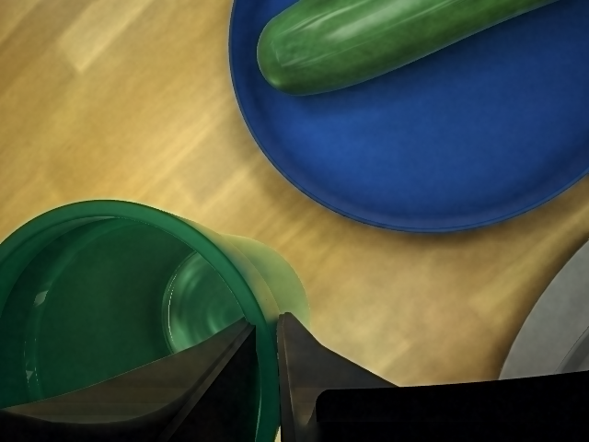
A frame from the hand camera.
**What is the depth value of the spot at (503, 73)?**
8.9 in

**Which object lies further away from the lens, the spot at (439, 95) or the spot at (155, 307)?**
The spot at (439, 95)

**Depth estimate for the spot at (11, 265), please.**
4.4 in

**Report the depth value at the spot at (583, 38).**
8.7 in

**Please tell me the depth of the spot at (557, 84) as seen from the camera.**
8.7 in

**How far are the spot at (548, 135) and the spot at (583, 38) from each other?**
1.8 in

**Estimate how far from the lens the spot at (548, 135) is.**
8.7 in

